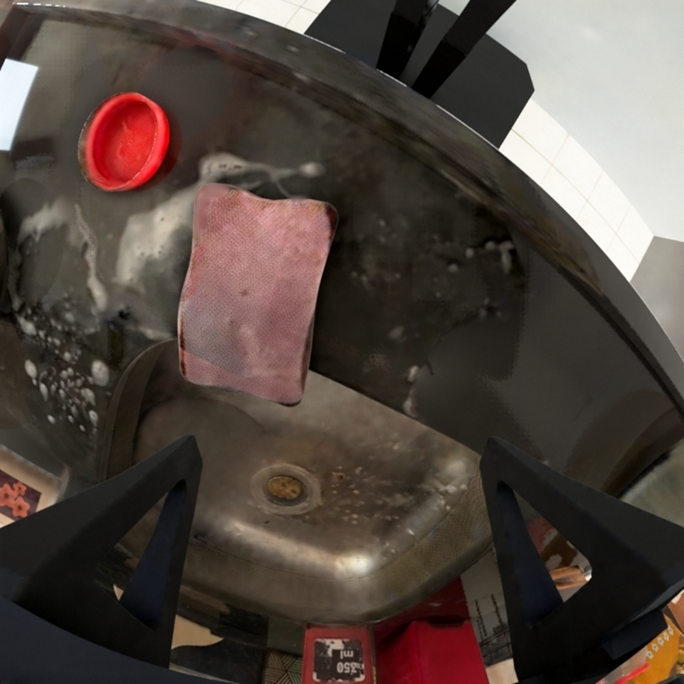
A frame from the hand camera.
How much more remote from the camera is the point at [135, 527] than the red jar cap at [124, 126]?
6.3 inches
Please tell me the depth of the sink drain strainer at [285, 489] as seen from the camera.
14.9 inches
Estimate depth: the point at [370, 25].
25.4 inches
